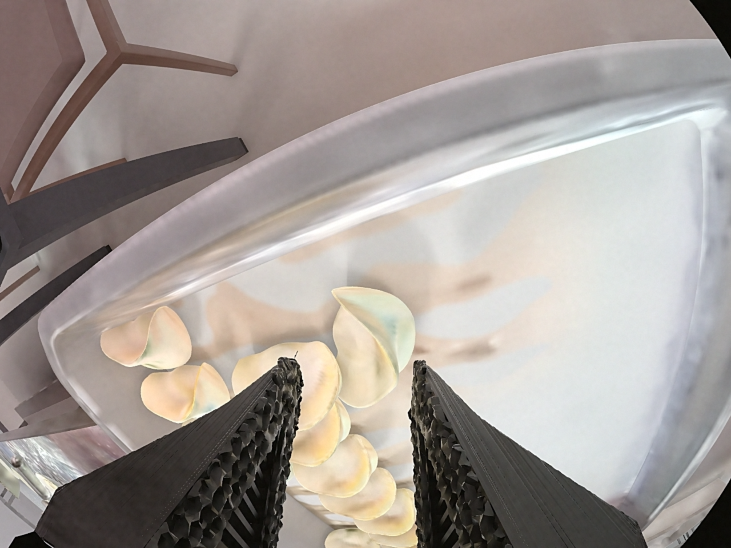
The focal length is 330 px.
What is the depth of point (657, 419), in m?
0.17
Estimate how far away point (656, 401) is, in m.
0.16
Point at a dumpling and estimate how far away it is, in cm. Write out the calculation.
Pixel: (369, 339)
Opposite edges: (372, 288), (376, 403)
Size in pixels = √((376 − 372)² + (403 − 288)²) = 115 px
Real size ≈ 4.2 cm
Distance from the camera = focal length × real size / size in pixels = 330 × 4.2 / 115 = 12.1 cm
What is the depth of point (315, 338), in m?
0.14
